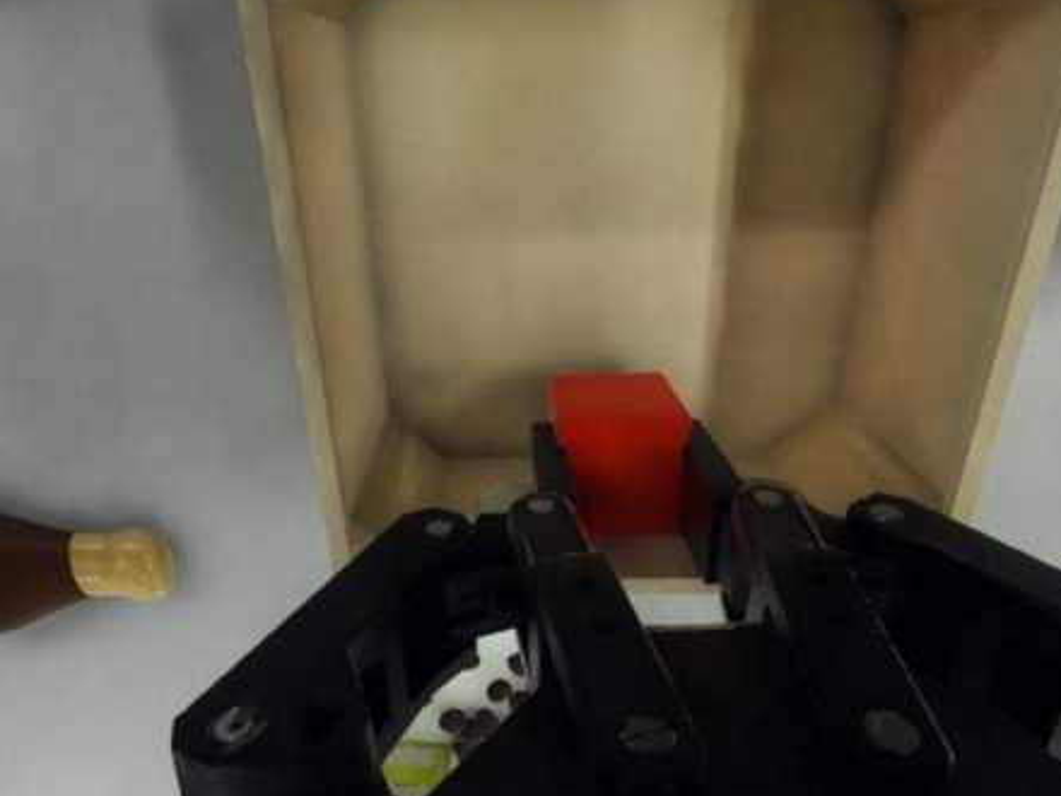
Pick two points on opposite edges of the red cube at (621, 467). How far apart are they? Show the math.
Real size ≈ 3.9 cm
Edge pixels: (619, 373), (624, 535)
Size in the image = √((624 - 619)² + (535 - 373)²) = 162 px
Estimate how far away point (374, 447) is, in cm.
18.0
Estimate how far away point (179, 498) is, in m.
0.219
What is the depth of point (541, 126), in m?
0.167
